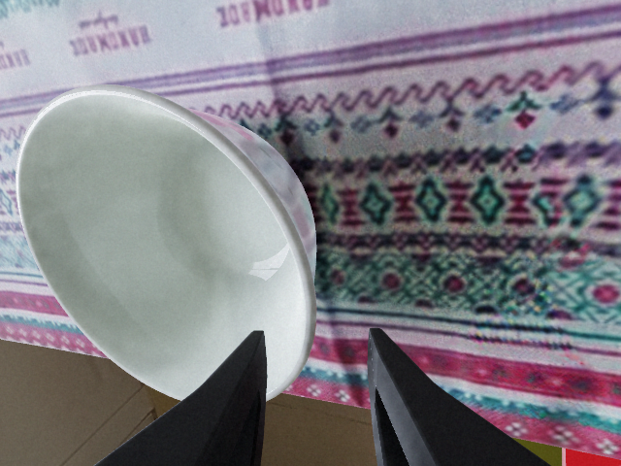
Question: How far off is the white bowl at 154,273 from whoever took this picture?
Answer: Approx. 18 centimetres.

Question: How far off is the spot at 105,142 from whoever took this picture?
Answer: Approx. 15 centimetres.

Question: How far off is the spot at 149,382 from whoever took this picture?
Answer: Approx. 16 centimetres.

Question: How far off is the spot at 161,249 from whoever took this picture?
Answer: Approx. 18 centimetres.

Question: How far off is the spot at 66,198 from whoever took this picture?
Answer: Approx. 15 centimetres.

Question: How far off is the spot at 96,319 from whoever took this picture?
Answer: Approx. 17 centimetres.

